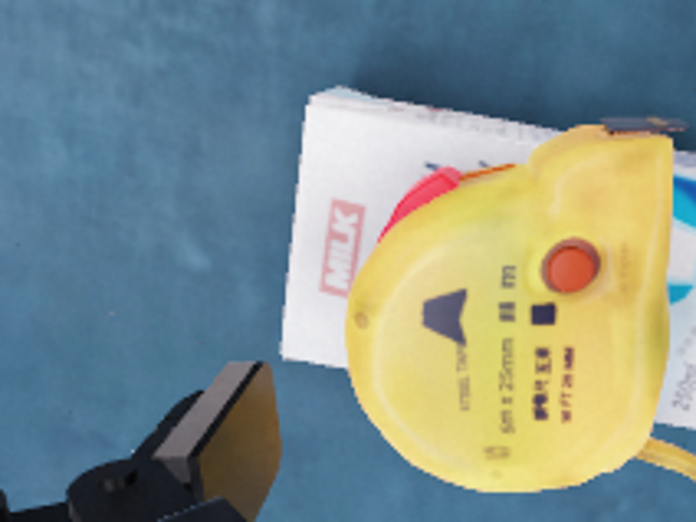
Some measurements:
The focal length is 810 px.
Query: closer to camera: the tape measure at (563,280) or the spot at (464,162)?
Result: The nearer one is the tape measure at (563,280).
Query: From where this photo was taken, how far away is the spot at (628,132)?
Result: About 151 mm.
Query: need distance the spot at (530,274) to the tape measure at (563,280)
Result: About 6 mm apart.
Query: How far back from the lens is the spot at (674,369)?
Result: It's roughly 189 mm from the lens.
